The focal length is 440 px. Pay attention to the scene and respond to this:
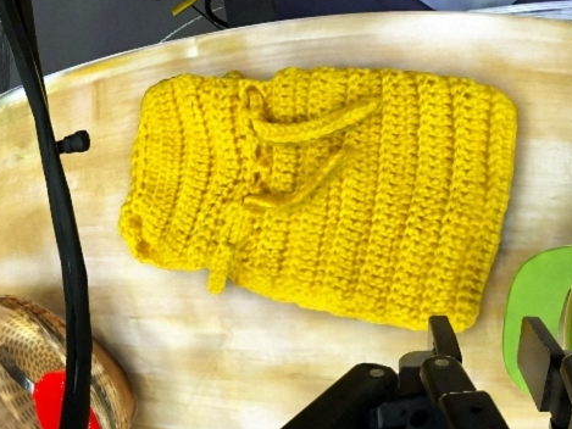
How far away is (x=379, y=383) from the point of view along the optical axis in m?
0.10

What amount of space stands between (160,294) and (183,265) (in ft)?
0.18

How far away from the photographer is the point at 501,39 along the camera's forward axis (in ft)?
0.90

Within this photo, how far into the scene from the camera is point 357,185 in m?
0.29

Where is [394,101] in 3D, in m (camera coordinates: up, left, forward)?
(0.076, -0.068, 0.279)

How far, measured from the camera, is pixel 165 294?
0.35 m

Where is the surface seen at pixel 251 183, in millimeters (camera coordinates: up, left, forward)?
(22, 24, 310)

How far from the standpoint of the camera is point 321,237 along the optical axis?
0.30 m

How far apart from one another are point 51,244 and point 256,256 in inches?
8.95

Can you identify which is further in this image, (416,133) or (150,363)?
(150,363)

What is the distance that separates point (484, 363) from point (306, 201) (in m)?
0.17

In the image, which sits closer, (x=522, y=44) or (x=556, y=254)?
(x=556, y=254)

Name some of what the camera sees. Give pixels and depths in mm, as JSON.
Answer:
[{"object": "yellow cloth", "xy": [216, 159], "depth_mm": 320}]

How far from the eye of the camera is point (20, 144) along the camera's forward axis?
0.41 meters

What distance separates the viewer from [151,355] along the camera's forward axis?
36.1cm

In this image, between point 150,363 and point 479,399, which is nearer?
point 479,399

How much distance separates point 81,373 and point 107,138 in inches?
11.56

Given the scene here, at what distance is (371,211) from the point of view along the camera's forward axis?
28.6 centimetres
